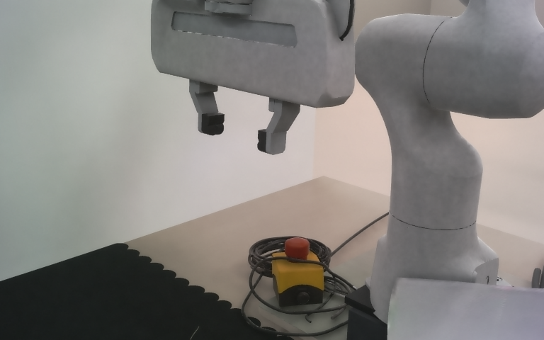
Q1. Say the depth of the emergency stop button at [305, 287].
A1. That's 37.1 in.

Q2. What's the distance to the surface at [76, 287] from the camera position?
A2. That's 40.0 in.

Q3. Given the surface at [253, 321] and the surface at [428, 102], return the one farther from the camera.
A3. Looks like the surface at [253, 321].

